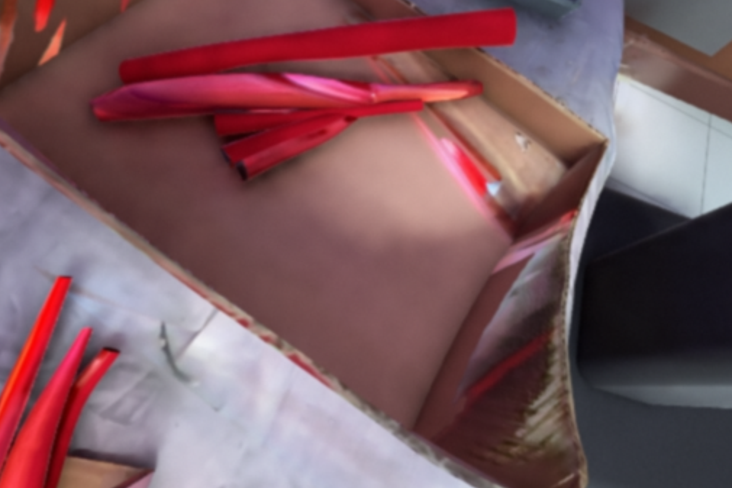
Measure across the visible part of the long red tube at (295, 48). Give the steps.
Actual span ≈ 25.2 cm
Endpoints: (119, 66), (515, 26)
Span in the image = √((515 - 119)² + (66 - 26)²) = 398 px
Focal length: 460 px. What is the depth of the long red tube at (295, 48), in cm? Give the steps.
Distance from the camera = focal length · actual span / span in the image = 460 · 25.2 / 398 = 29.1 cm
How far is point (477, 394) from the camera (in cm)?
22.0
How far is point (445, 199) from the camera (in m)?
0.320
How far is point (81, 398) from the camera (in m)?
0.219
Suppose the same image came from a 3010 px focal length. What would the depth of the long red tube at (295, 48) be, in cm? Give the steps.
Distance from the camera = focal length · actual span / span in the image = 3010 · 25.2 / 398 = 190.6 cm
